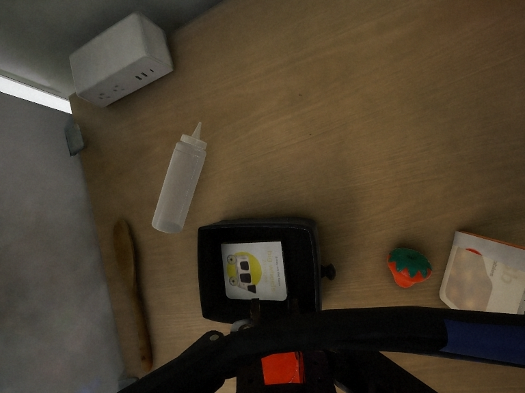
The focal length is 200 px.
**Question:** How far does the long wooden utensil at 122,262 lie from the point of view of this shot in inches?
**Answer:** 15.8 inches

**Question:** Determine if the end effector, advanced 7.6 inches along its pointing direction, would still be short of the small white book at 240,271.
**Answer:** no

**Question:** how much sideways and how much vertical for the gripper to target the red toy strawberry
(Unit: inches)
**Answer:** right by 6.7 inches and up by 0.7 inches

**Question:** Out of the point at 258,136 and the point at 418,18, which is closer to the end effector?
**Answer:** the point at 258,136

**Question:** For the small white book at 240,271, what's the left/right correction for the gripper in inches?
**Answer:** left by 1.7 inches

**Question:** how far do the fingers have to go forward to get to the red toy strawberry
(Unit: inches)
**Answer:** 2.9 inches

**Question:** Hey, is the clear squeeze bottle at 176,214 within 13 inches of your fingertips right now?
**Answer:** yes

